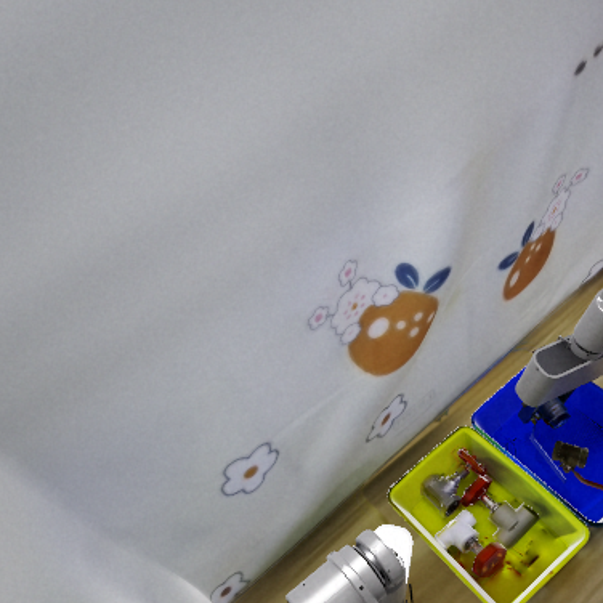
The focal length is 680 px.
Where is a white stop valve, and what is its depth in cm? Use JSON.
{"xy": [465, 538], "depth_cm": 102.8}
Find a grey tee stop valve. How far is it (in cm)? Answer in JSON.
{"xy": [443, 486], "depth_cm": 108.8}
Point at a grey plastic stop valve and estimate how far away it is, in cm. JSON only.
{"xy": [504, 534], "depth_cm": 102.1}
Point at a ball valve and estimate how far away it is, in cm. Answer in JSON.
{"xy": [560, 451], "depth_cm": 107.3}
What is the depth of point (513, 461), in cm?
103.8
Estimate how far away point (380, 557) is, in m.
0.641
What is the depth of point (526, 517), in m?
1.024
